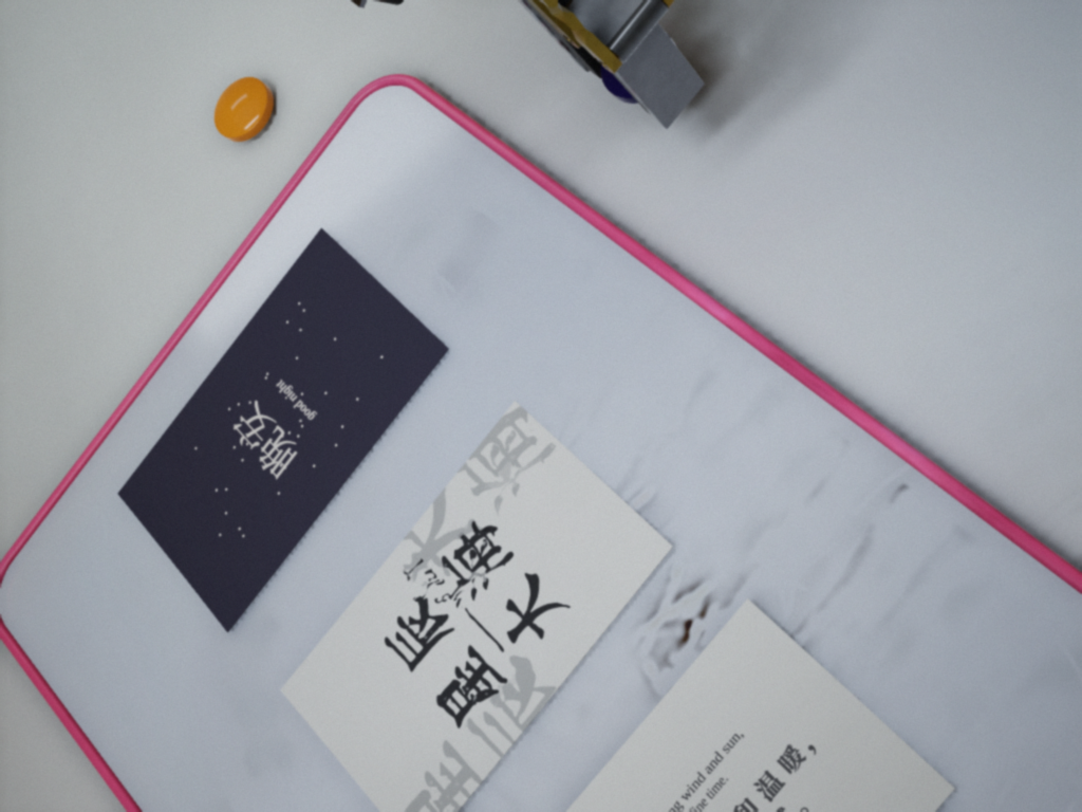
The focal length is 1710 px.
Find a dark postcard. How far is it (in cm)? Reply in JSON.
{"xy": [274, 480], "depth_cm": 69.1}
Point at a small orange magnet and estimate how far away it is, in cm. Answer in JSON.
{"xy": [254, 102], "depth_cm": 76.0}
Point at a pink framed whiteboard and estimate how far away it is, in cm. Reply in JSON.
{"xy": [620, 332], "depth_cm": 63.4}
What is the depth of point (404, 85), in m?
0.722
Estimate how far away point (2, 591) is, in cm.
74.8
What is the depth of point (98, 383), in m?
0.769
